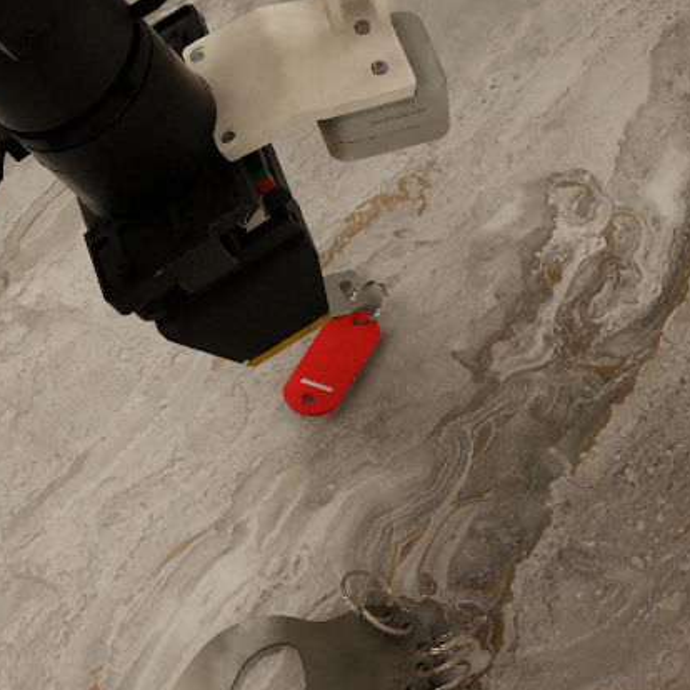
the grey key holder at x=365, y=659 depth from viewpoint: 1.25 m
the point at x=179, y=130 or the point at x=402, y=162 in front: the point at x=179, y=130
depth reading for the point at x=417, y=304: 1.35 m
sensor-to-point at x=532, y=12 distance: 1.44 m
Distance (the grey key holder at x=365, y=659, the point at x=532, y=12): 0.31 m
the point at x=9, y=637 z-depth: 1.27 m
